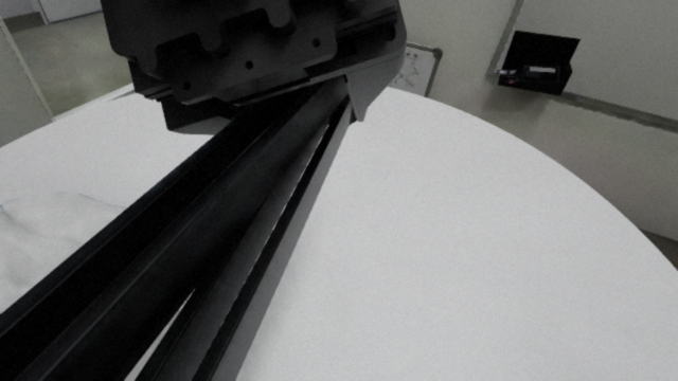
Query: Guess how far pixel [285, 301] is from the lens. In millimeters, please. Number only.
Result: 332
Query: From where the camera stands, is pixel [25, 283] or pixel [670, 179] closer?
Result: pixel [25, 283]
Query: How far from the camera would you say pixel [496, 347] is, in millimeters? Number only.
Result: 322
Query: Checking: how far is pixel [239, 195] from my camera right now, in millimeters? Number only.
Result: 107
